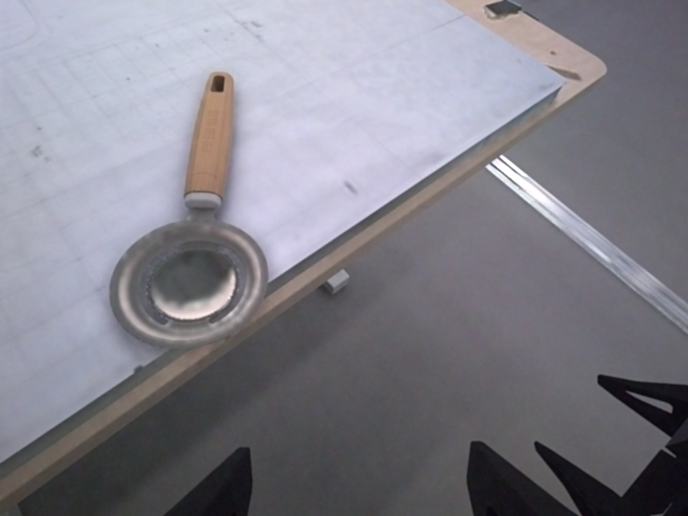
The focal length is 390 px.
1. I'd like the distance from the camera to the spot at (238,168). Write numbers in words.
Two hundred forty-seven millimetres.
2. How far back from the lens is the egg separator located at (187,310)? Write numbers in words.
One hundred ninety-one millimetres.
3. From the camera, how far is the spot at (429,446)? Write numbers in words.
Seven hundred fifty-seven millimetres.
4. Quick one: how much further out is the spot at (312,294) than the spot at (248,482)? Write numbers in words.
Seven hundred ninety-one millimetres.
